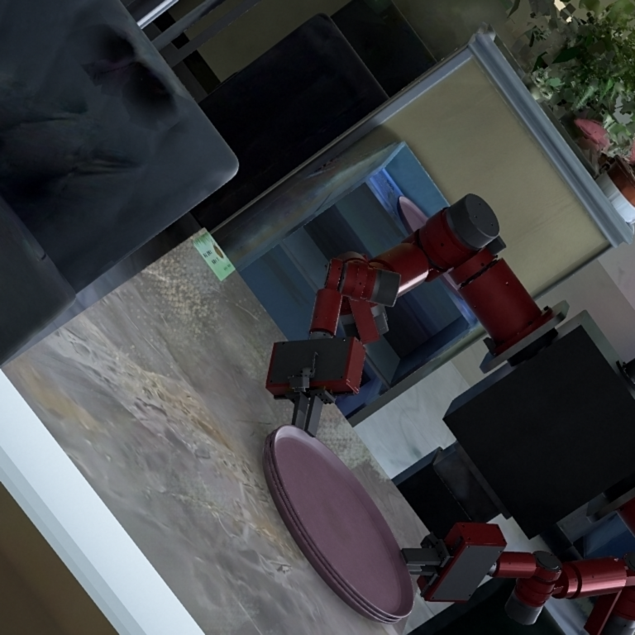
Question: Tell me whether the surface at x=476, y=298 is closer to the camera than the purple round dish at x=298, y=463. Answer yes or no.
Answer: no

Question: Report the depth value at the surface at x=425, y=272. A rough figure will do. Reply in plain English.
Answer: Roughly 3.8 m from the viewpoint.

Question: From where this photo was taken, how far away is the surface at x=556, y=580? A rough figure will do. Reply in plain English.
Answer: About 3.4 m.

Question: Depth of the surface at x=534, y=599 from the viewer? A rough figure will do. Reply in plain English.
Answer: Approximately 3.4 m.

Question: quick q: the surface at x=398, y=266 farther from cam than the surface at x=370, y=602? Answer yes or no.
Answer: yes

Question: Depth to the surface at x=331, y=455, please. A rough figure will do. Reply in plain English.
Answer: It's 3.3 m away.

